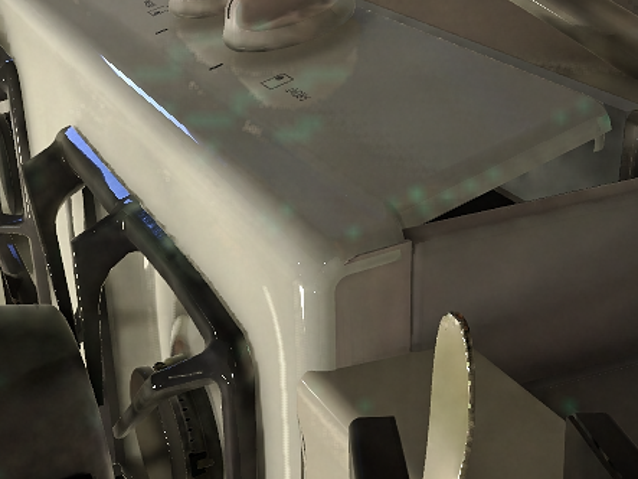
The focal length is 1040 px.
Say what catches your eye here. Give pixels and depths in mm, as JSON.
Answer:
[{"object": "silver spoon", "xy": [441, 473], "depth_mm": 216}, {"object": "burner grate", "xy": [66, 172], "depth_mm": 524}, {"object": "cooking pot", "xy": [59, 432], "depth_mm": 428}]

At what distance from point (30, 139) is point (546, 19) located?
38.9 cm

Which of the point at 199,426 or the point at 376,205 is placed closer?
the point at 376,205

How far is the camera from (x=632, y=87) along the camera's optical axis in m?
0.354

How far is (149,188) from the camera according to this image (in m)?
0.416

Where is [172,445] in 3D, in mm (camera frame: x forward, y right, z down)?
(451, -64, 89)

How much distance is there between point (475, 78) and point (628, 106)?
0.050 m

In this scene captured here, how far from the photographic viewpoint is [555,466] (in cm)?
24.1

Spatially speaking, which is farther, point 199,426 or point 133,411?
point 199,426

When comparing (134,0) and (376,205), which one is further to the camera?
(134,0)

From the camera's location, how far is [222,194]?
1.061 ft

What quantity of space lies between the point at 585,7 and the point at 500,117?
0.097 metres

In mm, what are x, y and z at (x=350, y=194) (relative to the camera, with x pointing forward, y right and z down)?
(301, 9, -13)

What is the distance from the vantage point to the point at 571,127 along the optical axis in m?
0.305

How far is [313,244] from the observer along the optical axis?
0.904 feet

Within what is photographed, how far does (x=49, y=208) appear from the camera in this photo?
1.691ft

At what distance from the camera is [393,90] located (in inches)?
14.06

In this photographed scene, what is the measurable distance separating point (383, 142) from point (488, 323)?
0.066 metres
